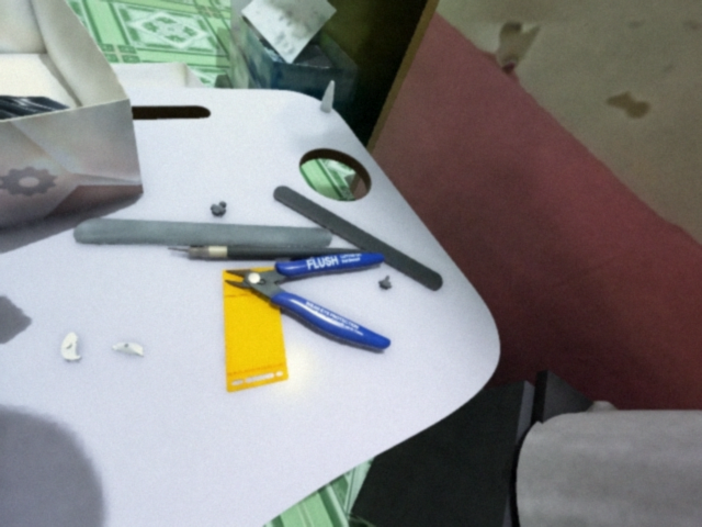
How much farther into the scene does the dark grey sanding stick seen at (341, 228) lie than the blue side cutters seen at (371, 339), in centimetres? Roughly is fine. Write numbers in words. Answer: six centimetres
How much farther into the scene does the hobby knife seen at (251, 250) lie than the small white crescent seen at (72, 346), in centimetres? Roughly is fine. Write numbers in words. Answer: six centimetres
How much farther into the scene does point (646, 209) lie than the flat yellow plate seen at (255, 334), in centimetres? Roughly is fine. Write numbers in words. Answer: nine centimetres
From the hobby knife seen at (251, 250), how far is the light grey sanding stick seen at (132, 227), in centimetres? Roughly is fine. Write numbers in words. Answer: eight centimetres
